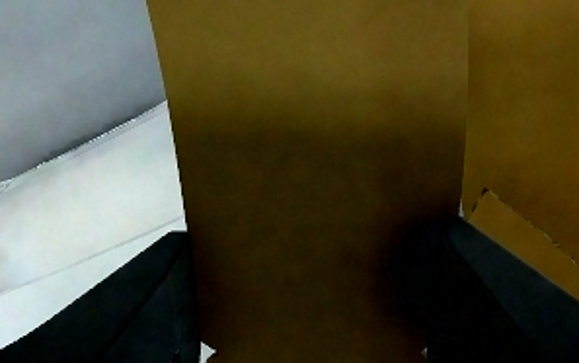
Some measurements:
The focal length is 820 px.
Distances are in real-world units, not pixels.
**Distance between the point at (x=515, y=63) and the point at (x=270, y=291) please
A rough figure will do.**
6 cm.

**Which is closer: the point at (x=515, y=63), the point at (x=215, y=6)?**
The point at (x=215, y=6).

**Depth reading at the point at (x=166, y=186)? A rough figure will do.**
13 cm.

